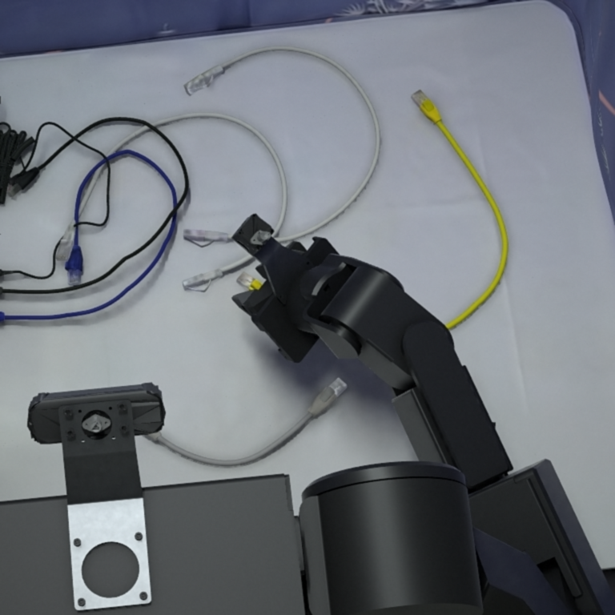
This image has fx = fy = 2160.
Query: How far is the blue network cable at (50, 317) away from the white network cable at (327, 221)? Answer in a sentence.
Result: I get 0.9 ft.
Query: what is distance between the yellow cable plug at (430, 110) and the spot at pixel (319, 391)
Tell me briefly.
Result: Roughly 1.0 ft.
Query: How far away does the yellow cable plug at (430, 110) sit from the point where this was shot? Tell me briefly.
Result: 7.1 ft or so.
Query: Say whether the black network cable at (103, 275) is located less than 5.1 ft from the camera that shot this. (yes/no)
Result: no
